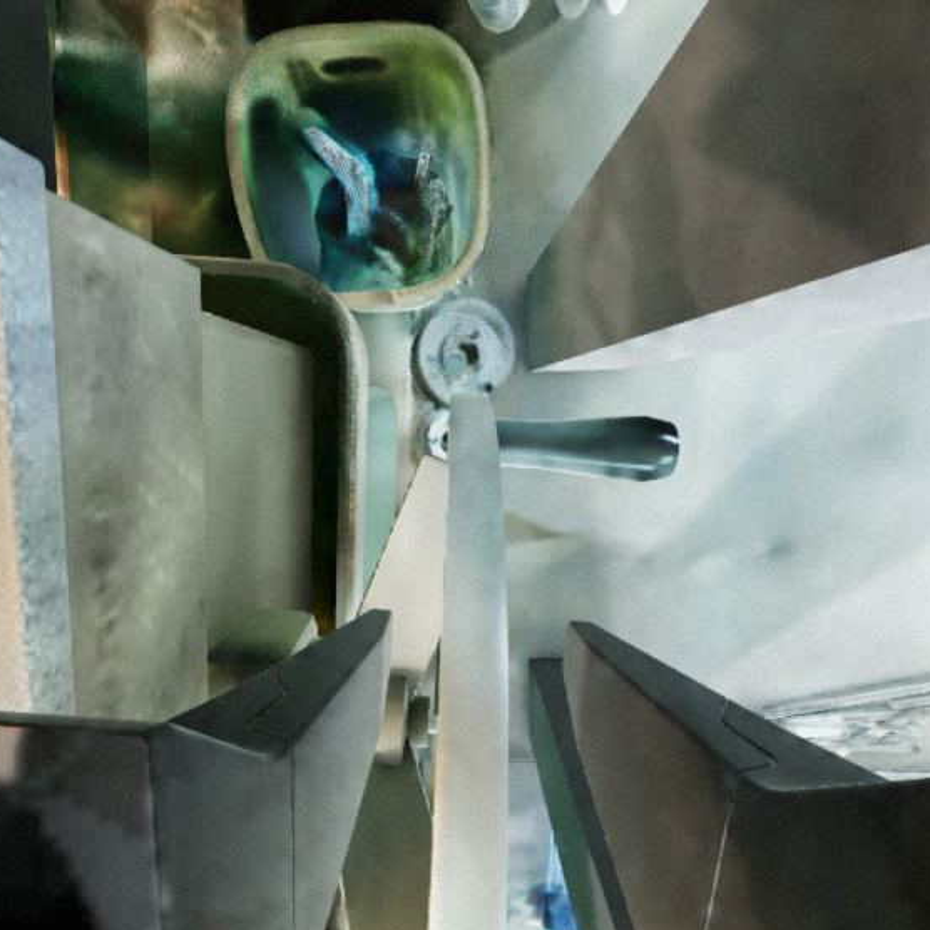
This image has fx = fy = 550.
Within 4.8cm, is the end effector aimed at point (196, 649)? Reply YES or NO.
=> NO.
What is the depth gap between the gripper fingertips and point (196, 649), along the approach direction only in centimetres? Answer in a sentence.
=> Along where the gripper points, the separation between its tips and point (196, 649) is 5.9cm.
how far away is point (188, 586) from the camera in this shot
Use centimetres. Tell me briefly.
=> From the lens, point (188, 586) is about 16.6cm away.
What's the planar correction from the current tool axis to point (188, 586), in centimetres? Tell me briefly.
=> Move the gripper 8.4cm to the left and 1.4cm down.
